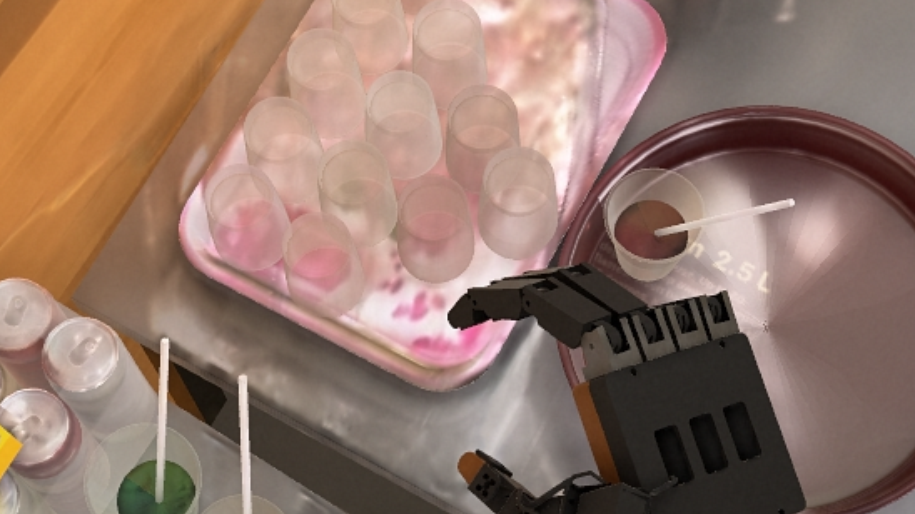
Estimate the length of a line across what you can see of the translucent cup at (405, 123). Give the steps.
Real size ≈ 5.6 cm
Opposite edges: (366, 132), (438, 117)
Size in the image = √((438 - 366)² + (132 - 117)²) = 74 px
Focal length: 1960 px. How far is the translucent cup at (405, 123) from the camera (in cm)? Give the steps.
Depth = focal length · real size / size in the image = 1960 · 5.6 / 74 = 148.3 cm
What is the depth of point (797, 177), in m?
1.502
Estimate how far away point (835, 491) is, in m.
1.415
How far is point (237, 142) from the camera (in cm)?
152.1
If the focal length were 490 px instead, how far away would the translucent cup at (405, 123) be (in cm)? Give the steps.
Depth = focal length · real size / size in the image = 490 · 5.6 / 74 = 37.1 cm
